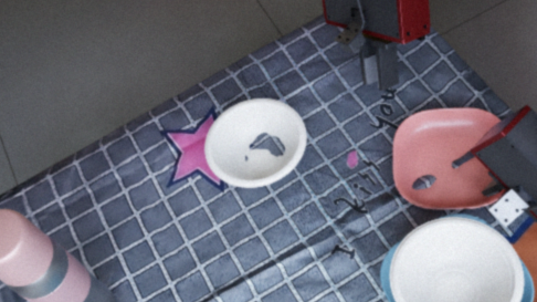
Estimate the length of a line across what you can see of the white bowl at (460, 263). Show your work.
Real size ≈ 13.7 cm
Edges: (390, 278), (523, 278)
Size in pixels = 523 − 390 = 133 px
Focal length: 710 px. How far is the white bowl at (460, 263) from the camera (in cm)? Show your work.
Depth = focal length × real size ÷ size in pixels = 710 × 13.7 ÷ 133 = 73.1 cm
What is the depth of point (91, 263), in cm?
96.1
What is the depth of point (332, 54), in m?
1.042
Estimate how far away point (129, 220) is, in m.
0.980
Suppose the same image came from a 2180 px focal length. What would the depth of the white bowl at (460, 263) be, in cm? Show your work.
Depth = focal length × real size ÷ size in pixels = 2180 × 13.7 ÷ 133 = 224.6 cm
